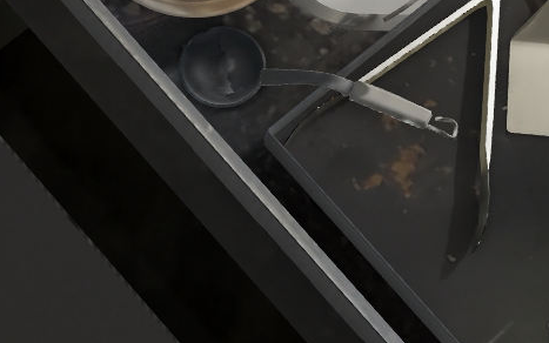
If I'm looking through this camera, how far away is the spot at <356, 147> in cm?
around 147 centimetres
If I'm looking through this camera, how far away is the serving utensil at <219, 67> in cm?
around 150 centimetres
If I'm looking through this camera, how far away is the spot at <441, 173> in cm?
around 147 centimetres
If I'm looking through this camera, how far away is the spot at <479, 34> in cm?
around 151 centimetres
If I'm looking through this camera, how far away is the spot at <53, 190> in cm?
around 236 centimetres
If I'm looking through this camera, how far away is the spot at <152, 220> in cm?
around 237 centimetres
